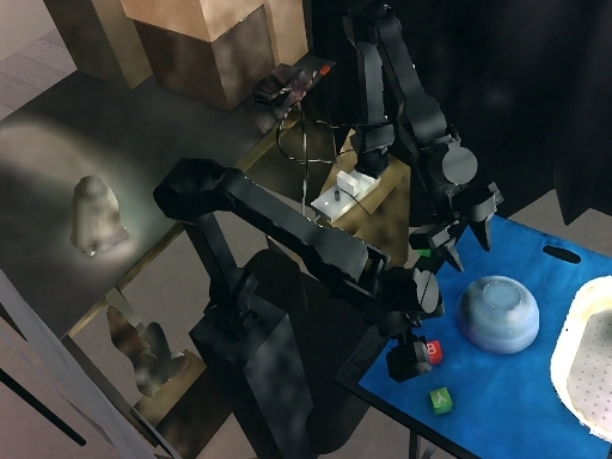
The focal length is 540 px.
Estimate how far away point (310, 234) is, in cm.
73.4
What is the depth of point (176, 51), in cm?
148.7
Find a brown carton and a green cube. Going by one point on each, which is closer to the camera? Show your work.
Brown carton: pixel (237, 57), depth: about 147.0 cm
Green cube: pixel (439, 402), depth: about 87.7 cm
Compare the depths: 87.7 < 147.0
Closer to the camera: green cube
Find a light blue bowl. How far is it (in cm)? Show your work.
Position in the image: (491, 306)
Edges: (454, 314), (539, 314)
Size in pixels = 539 - 454 = 85 px
Actual size: about 14.2 cm
Depth = focal length * actual size / size in pixels = 540 * 14.2 / 85 = 90.2 cm
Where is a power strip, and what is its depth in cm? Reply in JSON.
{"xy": [328, 206], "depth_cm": 158.3}
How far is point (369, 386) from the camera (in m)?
0.939
